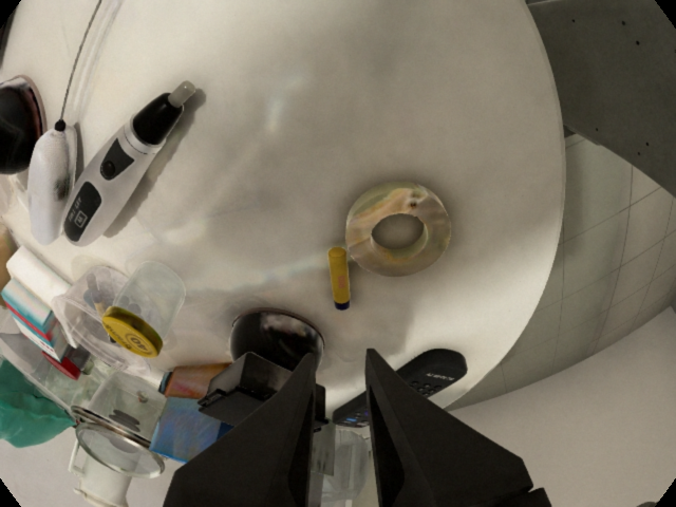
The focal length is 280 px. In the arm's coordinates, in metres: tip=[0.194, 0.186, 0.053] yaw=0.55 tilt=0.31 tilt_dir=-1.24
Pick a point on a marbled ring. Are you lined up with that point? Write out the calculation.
Marbled ring: at (436, 232)
Where the gripper would land: (344, 278)
Gap right in the image ≈ 0.042 m
Gap up in the image ≈ 0.032 m
Image right, in the arm's axes = (cos(yaw), sin(yaw)) = (cos(0.55), sin(0.55)) = (0.853, 0.523)
Image up, in the arm's axes = (-sin(yaw), cos(yaw)) = (-0.523, 0.853)
Move = gap right × image right + gap up × image up = 0.042 × (0.853, 0.523) + 0.032 × (-0.523, 0.853) = (0.019, 0.049) m
Target = tip + move = (0.194, 0.186) + (0.019, 0.049) = (0.213, 0.235) m
Distance to move = √(0.019² + 0.049²) = 0.053 m
Lined up (within 0.02 m)? 0.053 ≥ 0.02, so no
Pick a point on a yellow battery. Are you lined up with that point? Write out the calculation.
Yellow battery: at (340, 294)
Where the gripper would land: (344, 278)
Gap right in the image ≈ -0.002 m
Gap up in the image ≈ -0.011 m
Image right, in the arm's axes = (cos(yaw), sin(yaw)) = (cos(0.55), sin(0.55)) = (0.853, 0.523)
Image up, in the arm's axes = (-sin(yaw), cos(yaw)) = (-0.523, 0.853)
Move = gap right × image right + gap up × image up = -0.002 × (0.853, 0.523) + (-0.011) × (-0.523, 0.853) = (0.004, -0.010) m
Target = tip + move = (0.194, 0.186) + (0.004, -0.010) = (0.198, 0.176) m
Distance to move = √(0.004² + (-0.010)²) = 0.011 m
Lined up (within 0.02 m)? 0.011 < 0.02, so yes
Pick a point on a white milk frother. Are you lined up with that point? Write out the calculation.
White milk frother: at (57, 170)
Where the gripper would land: (344, 278)
Gap right in the image ≈ -0.156 m
Gap up in the image ≈ 0.080 m
Image right, in the arm's axes = (cos(yaw), sin(yaw)) = (cos(0.55), sin(0.55)) = (0.853, 0.523)
Image up, in the arm's axes = (-sin(yaw), cos(yaw)) = (-0.523, 0.853)
Move = gap right × image right + gap up × image up = -0.156 × (0.853, 0.523) + 0.080 × (-0.523, 0.853) = (-0.175, -0.013) m
Target = tip + move = (0.194, 0.186) + (-0.175, -0.013) = (0.019, 0.173) m
Distance to move = √((-0.175)² + (-0.013)²) = 0.175 m
Lined up (within 0.02 m)? 0.175 ≥ 0.02, so no
